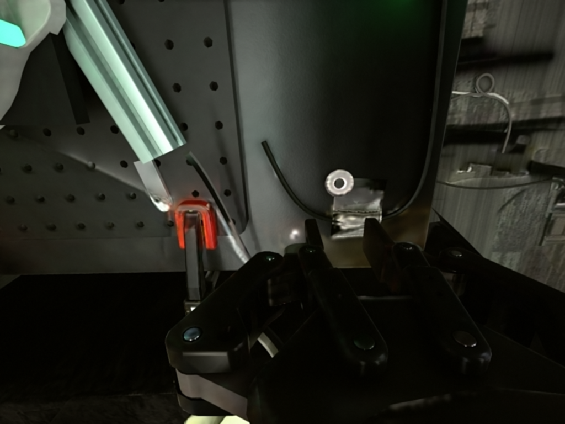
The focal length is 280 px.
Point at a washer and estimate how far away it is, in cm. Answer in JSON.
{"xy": [328, 183], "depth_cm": 22.4}
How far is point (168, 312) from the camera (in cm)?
38.8
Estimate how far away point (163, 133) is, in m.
0.178
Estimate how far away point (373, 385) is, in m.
0.067
